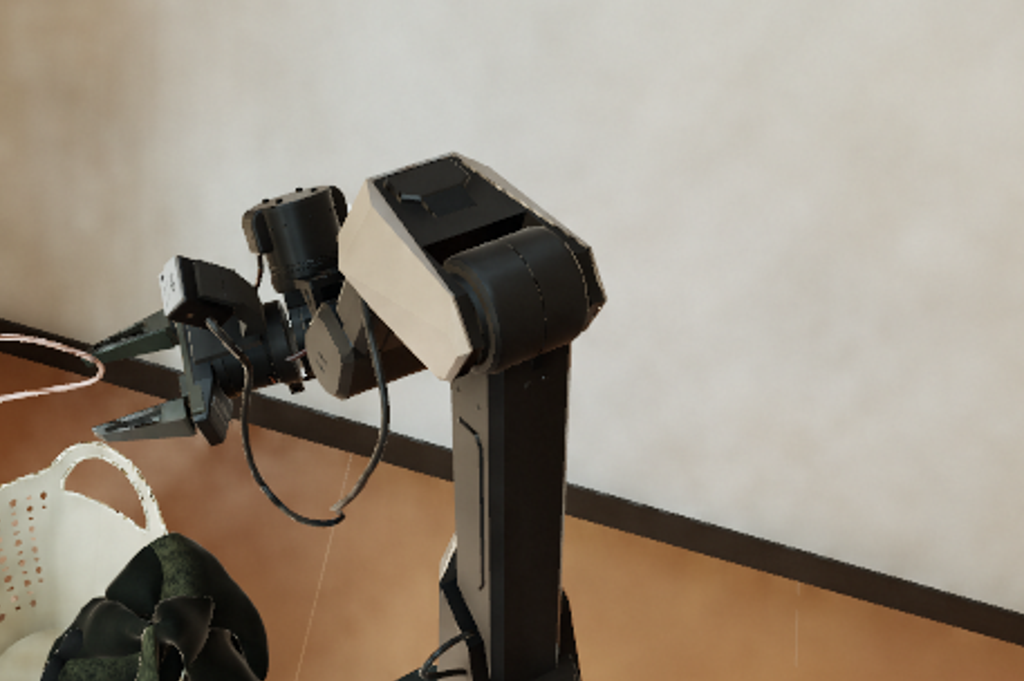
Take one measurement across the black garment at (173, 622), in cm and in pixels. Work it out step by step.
Real size: about 23.5 cm
Edge pixels: (69, 626), (261, 619)
Size in pixels = sqrt((261 - 69)^2 + (626 - 619)^2) = 192 px
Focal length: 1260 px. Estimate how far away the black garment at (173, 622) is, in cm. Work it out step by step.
Distance from the camera = focal length * real size / size in pixels = 1260 * 23.5 / 192 = 154.2 cm
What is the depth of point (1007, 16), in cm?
116.4
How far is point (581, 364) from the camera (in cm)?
172.3
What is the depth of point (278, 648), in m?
1.851
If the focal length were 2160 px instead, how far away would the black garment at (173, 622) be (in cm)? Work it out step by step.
Distance from the camera = focal length * real size / size in pixels = 2160 * 23.5 / 192 = 264.4 cm
